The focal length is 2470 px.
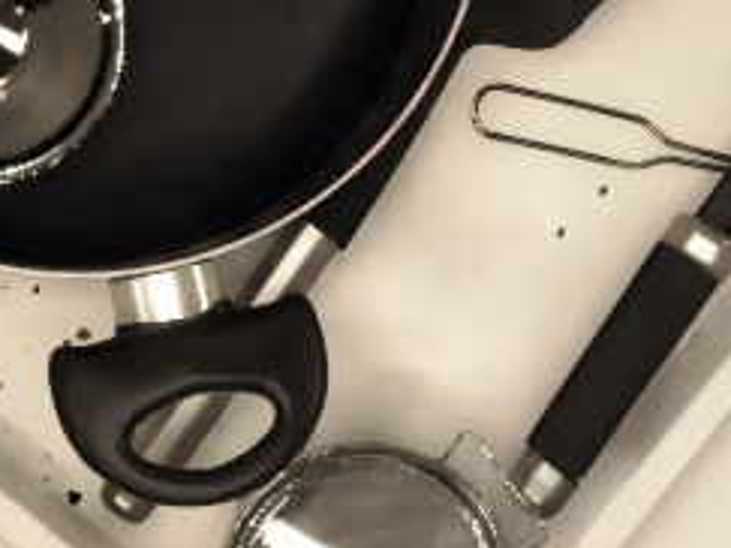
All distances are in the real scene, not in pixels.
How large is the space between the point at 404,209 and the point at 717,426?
0.13 m

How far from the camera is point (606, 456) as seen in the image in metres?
0.85

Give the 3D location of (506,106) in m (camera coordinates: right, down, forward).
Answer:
(0.048, -0.057, 0.849)

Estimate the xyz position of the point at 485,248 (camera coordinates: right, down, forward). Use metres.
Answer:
(0.041, -0.009, 0.850)

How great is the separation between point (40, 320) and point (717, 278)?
0.749 feet

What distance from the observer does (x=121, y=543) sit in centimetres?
83.5

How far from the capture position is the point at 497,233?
851 mm

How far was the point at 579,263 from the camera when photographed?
0.85m

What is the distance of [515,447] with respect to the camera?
2.805ft

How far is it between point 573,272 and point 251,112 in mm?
125

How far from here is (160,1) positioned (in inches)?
32.57

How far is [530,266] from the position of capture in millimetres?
853

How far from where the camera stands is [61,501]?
32.67 inches
